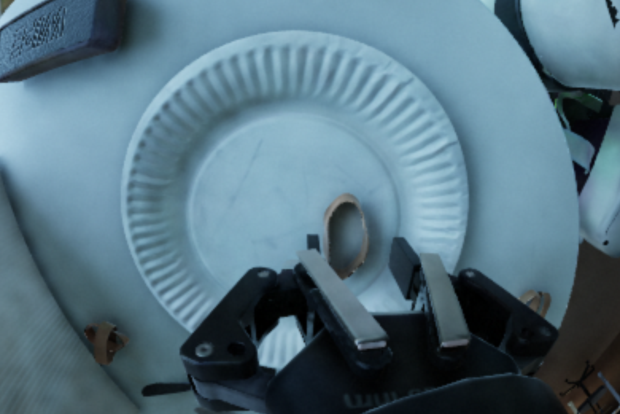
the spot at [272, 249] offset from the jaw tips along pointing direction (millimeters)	12
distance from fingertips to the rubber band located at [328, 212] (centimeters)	3
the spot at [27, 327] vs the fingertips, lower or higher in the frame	lower
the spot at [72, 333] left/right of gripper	left
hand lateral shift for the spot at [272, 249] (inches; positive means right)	-2
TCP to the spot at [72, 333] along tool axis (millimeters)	9
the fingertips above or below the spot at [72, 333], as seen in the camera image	above
